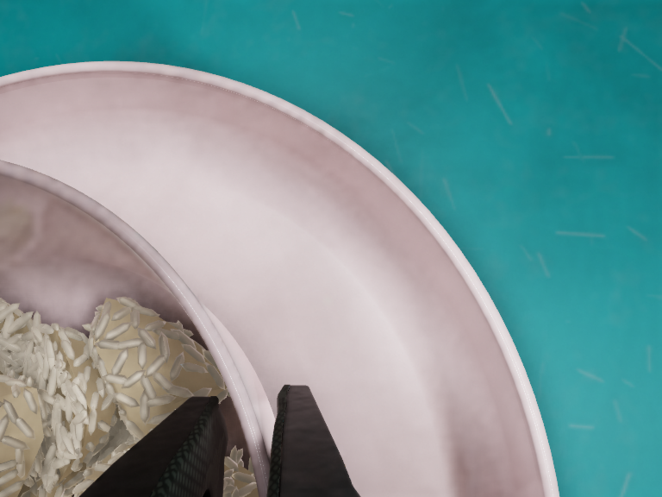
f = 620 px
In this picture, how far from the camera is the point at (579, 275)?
0.128 metres
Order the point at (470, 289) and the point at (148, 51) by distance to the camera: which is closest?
the point at (470, 289)
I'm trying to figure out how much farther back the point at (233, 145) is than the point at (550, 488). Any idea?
0.039 metres
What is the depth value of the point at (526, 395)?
0.102 metres
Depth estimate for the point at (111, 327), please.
0.116 metres
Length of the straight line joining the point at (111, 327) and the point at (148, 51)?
0.076 metres
